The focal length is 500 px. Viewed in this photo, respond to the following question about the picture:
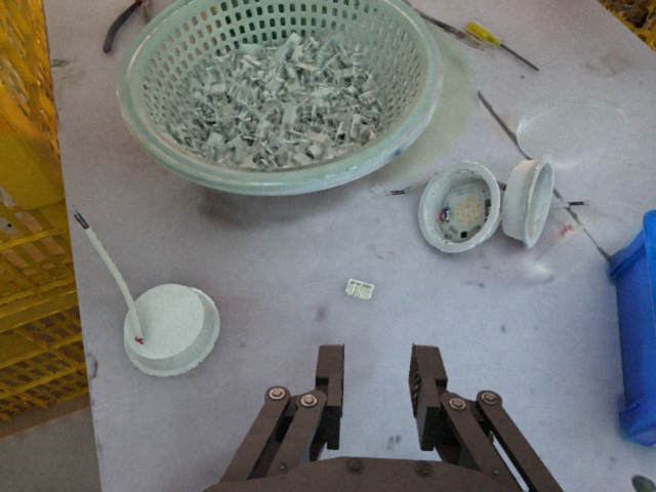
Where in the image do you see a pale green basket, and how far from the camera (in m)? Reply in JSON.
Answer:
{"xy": [175, 152], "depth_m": 0.351}

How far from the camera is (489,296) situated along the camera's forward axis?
0.385 m

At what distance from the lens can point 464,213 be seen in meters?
0.406

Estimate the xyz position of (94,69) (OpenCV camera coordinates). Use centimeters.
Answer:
(-25.7, -19.5, 54.5)

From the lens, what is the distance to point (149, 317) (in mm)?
366

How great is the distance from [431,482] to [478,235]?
0.279 metres

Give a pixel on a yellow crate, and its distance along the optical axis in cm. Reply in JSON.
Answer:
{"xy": [57, 300], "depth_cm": 84.1}

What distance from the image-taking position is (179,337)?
0.357 metres

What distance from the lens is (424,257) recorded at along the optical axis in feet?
1.331

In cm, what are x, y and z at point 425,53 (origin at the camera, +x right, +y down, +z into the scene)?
(7.9, -15.6, 40.2)

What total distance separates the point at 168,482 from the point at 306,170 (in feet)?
0.746

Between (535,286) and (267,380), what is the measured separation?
219mm

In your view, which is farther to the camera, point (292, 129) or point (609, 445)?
point (292, 129)

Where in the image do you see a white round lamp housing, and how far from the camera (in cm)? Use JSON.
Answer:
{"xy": [174, 319], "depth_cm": 36.4}

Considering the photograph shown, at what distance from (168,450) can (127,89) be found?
26.8 centimetres

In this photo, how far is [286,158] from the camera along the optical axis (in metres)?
0.434

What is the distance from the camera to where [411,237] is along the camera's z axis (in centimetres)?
41.6

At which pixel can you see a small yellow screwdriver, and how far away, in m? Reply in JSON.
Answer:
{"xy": [475, 31], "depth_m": 0.541}

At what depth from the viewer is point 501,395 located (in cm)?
34.7

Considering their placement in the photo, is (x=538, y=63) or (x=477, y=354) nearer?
(x=477, y=354)

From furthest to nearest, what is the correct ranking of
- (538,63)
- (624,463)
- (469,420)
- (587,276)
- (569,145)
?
(538,63)
(569,145)
(587,276)
(624,463)
(469,420)
